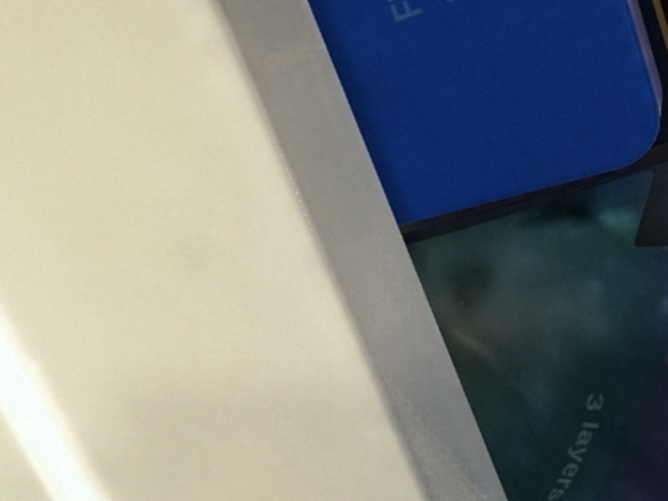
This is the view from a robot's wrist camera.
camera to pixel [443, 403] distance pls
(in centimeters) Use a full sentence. The range from the camera to pixel [443, 403] is 21.1cm.
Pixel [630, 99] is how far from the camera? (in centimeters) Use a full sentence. The camera is separated from pixel [630, 99] by 28.8cm.
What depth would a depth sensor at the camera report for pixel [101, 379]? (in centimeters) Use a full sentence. The distance from the camera to pixel [101, 379] is 20.6cm.
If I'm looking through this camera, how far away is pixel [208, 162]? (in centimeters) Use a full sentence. In this image, the depth of pixel [208, 162] is roughly 17.7cm.
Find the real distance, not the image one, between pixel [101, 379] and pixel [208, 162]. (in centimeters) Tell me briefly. Straight-line distance, pixel [101, 379] to pixel [208, 162]: 5.7cm.
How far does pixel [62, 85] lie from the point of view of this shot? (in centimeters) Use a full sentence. The camera depth at pixel [62, 85] is 18.0cm.
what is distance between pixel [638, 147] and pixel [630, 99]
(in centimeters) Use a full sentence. The segment joining pixel [638, 147] and pixel [630, 99] has a length of 1.4cm.
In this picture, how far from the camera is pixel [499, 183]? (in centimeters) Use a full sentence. Measured from the camera, pixel [499, 183] is 31.0cm away.
